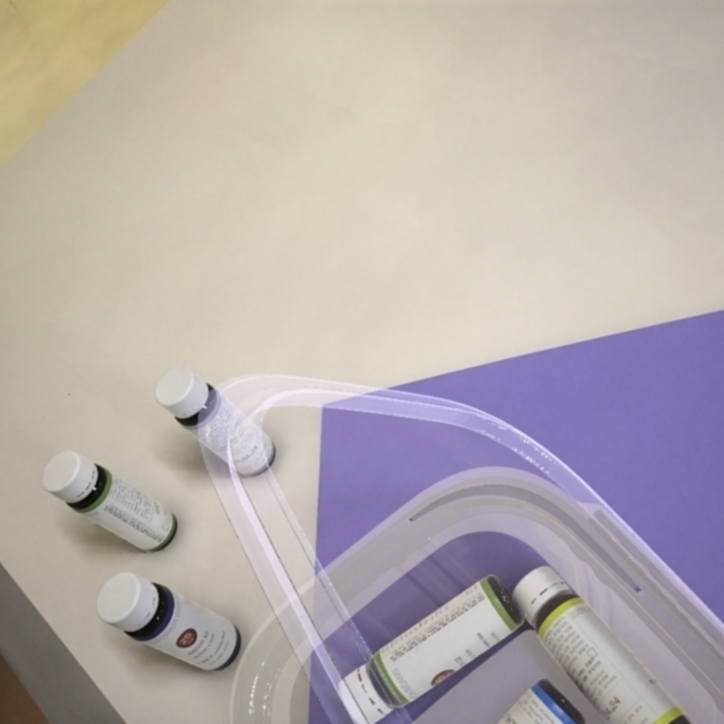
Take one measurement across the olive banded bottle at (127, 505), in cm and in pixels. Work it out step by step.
Physical size ≈ 2.3 cm
Opposite edges: (112, 531), (138, 490)
Size in the image = √((138 - 112)² + (531 - 490)²) = 49 px
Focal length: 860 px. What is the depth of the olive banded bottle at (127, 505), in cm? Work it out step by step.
Depth = focal length · physical size / size in the image = 860 · 2.3 / 49 = 40.4 cm
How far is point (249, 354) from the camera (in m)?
0.502
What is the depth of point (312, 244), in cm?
53.2
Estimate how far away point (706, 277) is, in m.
0.415
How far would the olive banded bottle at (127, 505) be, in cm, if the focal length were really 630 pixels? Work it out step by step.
Depth = focal length · physical size / size in the image = 630 · 2.3 / 49 = 29.6 cm
